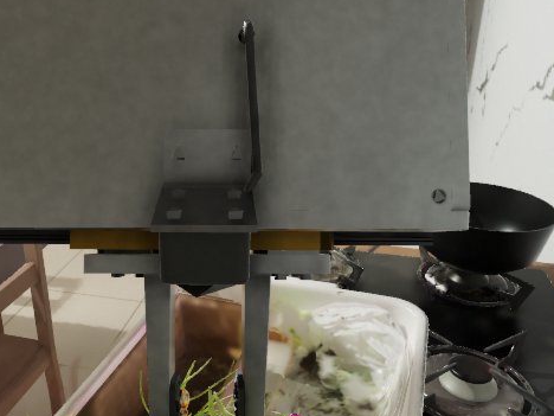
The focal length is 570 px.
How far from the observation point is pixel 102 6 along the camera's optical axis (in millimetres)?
176

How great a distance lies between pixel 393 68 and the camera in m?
0.185

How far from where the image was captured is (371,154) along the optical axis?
182 millimetres

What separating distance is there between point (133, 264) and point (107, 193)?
0.024 m

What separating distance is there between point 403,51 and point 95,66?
0.098 metres

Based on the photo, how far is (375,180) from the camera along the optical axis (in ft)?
0.596

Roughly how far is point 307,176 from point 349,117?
0.90 inches

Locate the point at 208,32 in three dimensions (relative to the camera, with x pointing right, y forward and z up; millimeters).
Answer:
(-23, 179, 56)

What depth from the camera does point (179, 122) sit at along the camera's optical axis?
17.6 cm

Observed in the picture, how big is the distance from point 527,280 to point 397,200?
0.845 m

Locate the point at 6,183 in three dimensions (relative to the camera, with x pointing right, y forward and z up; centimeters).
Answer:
(-8.5, 17.0, 0.8)

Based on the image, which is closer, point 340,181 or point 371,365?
point 340,181

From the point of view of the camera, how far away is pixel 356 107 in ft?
0.599

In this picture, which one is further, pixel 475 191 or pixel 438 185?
pixel 475 191

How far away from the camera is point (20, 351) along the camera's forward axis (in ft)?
4.834

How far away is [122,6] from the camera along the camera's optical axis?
177 mm

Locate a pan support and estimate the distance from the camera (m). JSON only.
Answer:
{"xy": [543, 414], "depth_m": 0.598}
